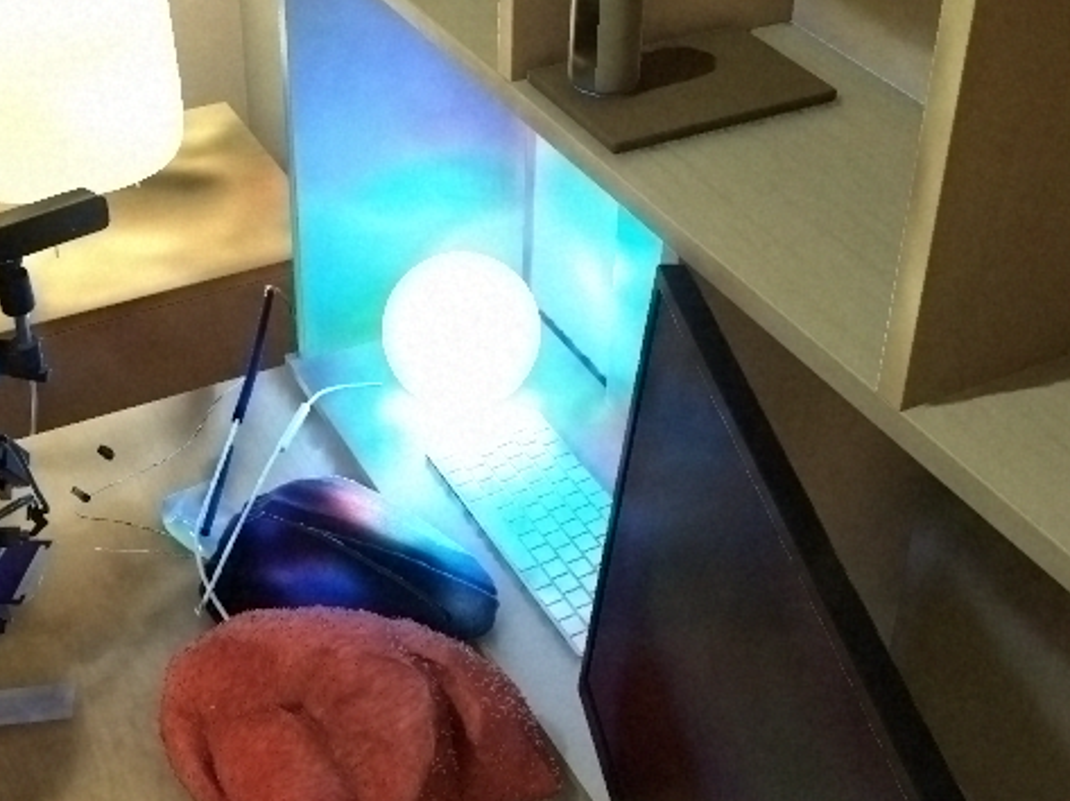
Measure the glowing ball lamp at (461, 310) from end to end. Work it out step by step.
Actual size ~ 14.2 cm
Endpoints: (461, 251), (461, 409)
Apparent size = 409 - 251 = 158 px
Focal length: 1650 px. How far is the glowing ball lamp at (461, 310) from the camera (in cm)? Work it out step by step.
Distance = focal length * actual size / apparent size = 1650 * 14.2 / 158 = 148.3 cm
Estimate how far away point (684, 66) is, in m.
1.049
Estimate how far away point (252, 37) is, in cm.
235.4
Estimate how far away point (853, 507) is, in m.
1.101
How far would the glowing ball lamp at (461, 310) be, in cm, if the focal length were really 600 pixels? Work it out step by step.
Distance = focal length * actual size / apparent size = 600 * 14.2 / 158 = 53.9 cm
